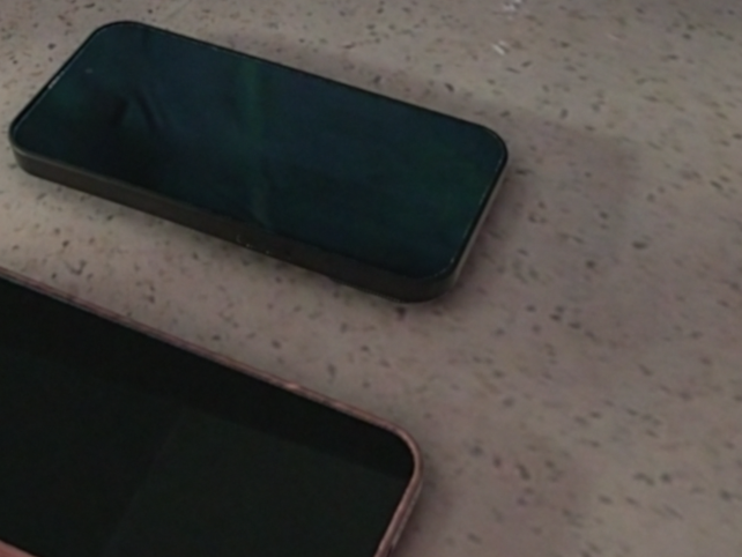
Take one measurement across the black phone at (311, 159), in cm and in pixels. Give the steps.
Real span ≈ 14.5 cm
Edge pixels: (58, 77), (474, 213)
Span in the image = sqrt((474 - 58)^2 + (213 - 77)^2) = 438 px
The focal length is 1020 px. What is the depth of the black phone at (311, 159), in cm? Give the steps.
Depth = focal length * real span / span in the image = 1020 * 14.5 / 438 = 33.8 cm
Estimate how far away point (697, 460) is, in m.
0.274
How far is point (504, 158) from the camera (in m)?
0.319
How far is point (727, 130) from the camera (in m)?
0.346
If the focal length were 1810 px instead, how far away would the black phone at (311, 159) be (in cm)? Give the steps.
Depth = focal length * real span / span in the image = 1810 * 14.5 / 438 = 59.9 cm
